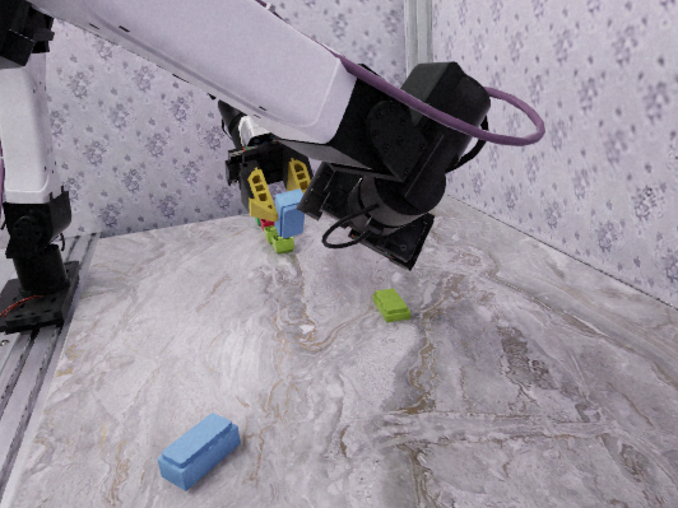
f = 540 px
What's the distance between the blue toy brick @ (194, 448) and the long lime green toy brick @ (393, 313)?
Just about 297 mm.

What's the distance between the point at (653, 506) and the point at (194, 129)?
Just about 972 mm.

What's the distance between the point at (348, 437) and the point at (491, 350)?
Just about 198 mm.

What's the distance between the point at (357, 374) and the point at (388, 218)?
Just about 211 mm.

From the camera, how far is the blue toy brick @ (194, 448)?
Estimated at 454 mm.

